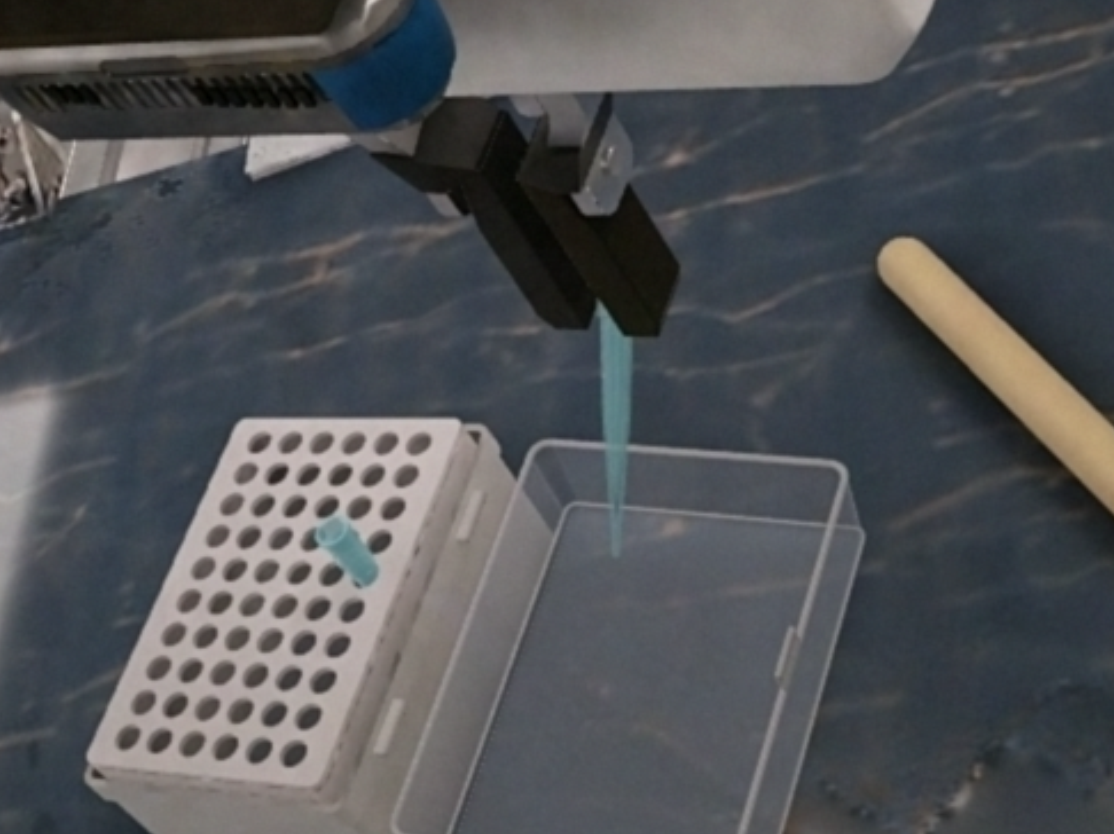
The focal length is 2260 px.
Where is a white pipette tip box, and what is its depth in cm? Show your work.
Position in the image: (306, 727)
Endpoints: (149, 616), (818, 703)
Apparent size = √((818 − 149)² + (703 − 616)²) = 675 px
True size ≈ 18.0 cm
Depth = focal length × true size / apparent size = 2260 × 18.0 / 675 = 60.3 cm
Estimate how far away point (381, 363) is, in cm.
71.5
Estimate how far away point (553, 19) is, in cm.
37.9
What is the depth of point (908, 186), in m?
0.659
